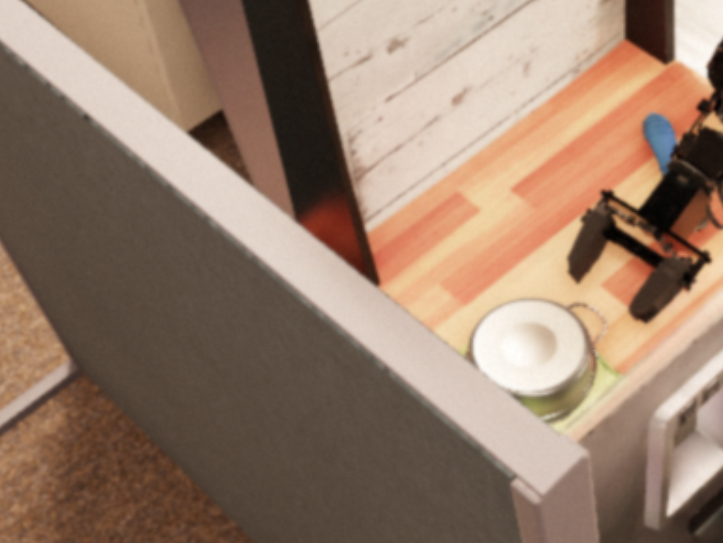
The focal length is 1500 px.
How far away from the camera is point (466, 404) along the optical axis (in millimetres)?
781

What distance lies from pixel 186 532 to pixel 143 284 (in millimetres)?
555

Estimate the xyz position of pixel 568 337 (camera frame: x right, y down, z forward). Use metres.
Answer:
(0.145, 0.046, 1.049)

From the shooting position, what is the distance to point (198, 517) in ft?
5.438

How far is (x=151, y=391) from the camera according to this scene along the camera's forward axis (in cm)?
149.1

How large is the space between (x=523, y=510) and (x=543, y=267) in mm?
398

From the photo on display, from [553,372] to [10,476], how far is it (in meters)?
0.880

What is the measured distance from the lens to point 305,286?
0.844 meters

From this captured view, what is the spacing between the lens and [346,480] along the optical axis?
106.3cm

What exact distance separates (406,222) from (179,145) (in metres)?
0.303

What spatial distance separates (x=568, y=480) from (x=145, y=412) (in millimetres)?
924

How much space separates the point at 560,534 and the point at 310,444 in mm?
319

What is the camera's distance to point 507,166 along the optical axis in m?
1.208

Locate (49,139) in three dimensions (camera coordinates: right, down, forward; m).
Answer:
(-0.220, -0.093, 1.080)

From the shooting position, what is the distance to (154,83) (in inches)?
75.64

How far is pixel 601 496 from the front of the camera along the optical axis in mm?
1198

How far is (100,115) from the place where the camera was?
948mm

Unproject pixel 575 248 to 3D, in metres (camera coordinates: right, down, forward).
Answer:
(0.156, -0.016, 1.086)
